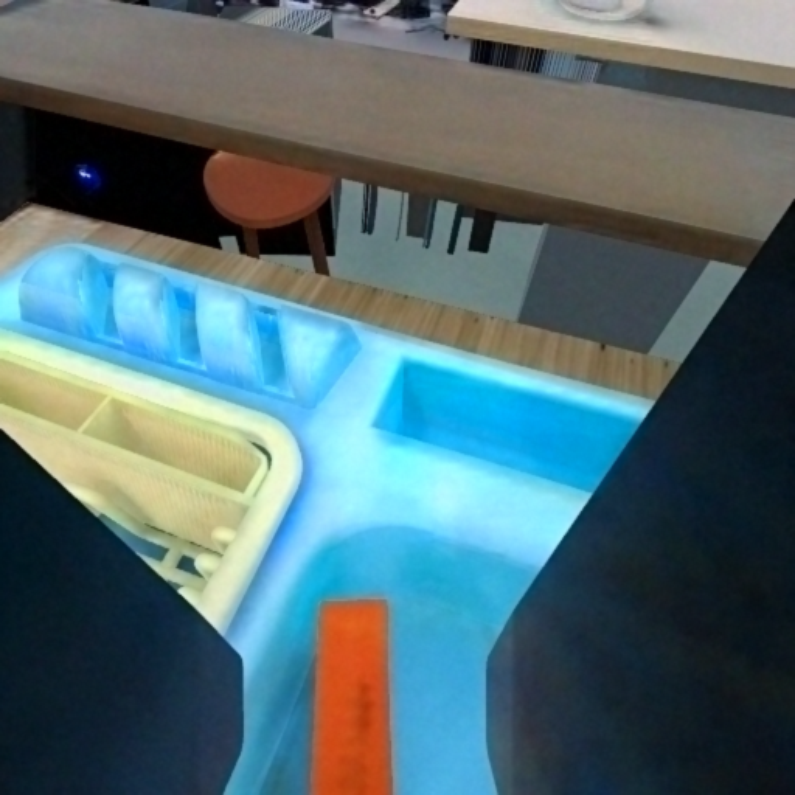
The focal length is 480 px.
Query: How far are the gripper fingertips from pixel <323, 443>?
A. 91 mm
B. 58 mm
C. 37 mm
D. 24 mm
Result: A. 91 mm
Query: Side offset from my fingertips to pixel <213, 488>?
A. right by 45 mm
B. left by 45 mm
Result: B. left by 45 mm
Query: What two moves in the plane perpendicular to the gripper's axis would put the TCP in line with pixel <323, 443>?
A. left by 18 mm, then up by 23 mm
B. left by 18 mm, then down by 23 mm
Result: A. left by 18 mm, then up by 23 mm
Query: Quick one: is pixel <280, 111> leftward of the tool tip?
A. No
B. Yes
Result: B. Yes
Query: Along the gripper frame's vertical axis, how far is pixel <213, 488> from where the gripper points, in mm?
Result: up by 13 mm
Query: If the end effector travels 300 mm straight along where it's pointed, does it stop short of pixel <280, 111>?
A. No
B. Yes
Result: A. No
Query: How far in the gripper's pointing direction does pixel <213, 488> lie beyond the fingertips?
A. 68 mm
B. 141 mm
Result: A. 68 mm
